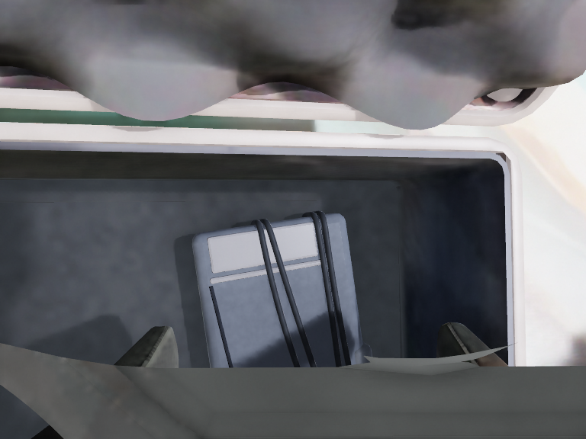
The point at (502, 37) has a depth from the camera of 82 mm.
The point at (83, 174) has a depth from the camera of 119 mm.
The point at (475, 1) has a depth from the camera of 77 mm.
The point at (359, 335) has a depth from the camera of 141 mm.
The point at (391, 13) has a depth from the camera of 76 mm.
